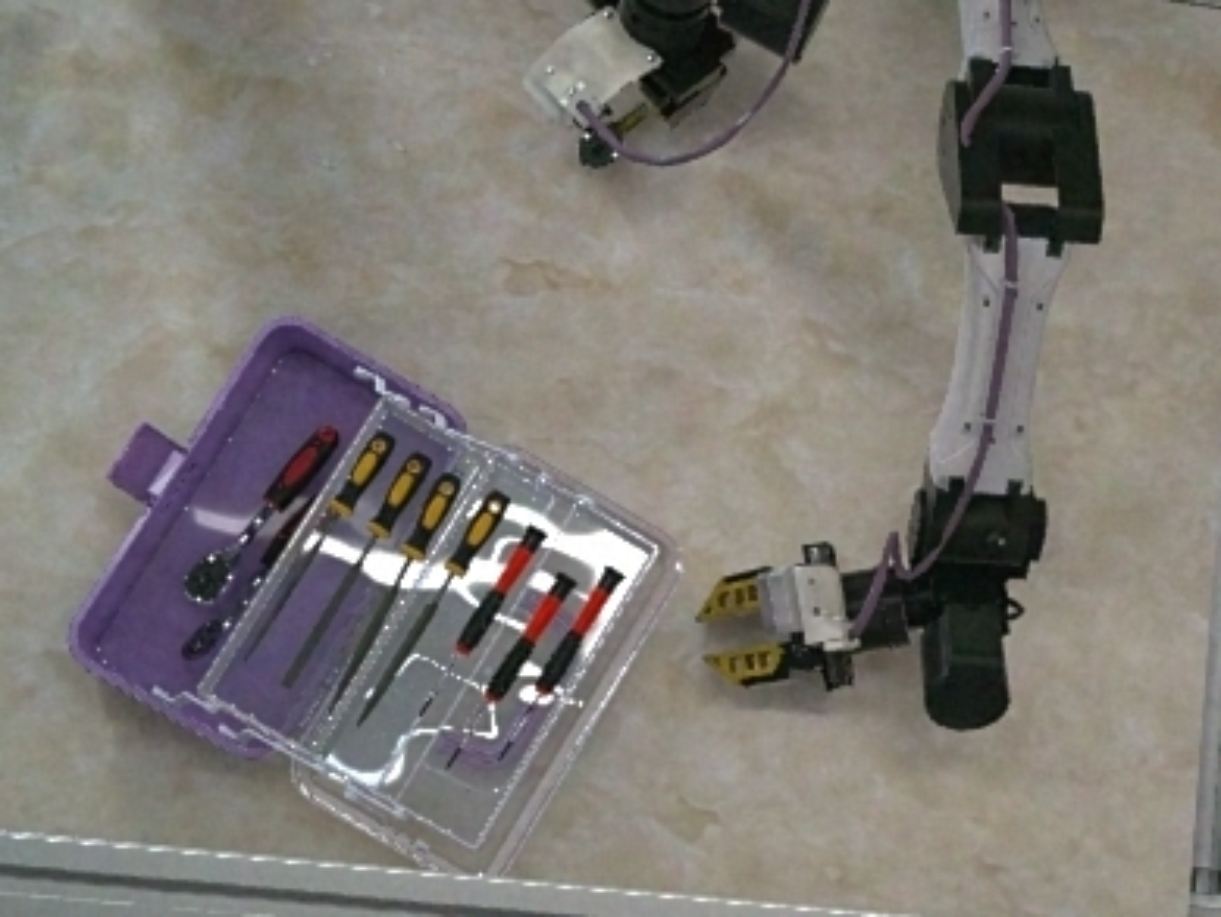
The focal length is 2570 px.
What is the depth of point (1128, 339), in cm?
188.4
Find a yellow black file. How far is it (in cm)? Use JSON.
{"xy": [483, 527], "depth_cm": 165.5}
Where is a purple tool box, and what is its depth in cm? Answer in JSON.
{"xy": [461, 827], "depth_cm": 164.9}
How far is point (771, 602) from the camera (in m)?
1.668
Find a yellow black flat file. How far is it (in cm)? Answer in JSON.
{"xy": [408, 489], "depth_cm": 168.5}
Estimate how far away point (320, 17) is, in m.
1.797
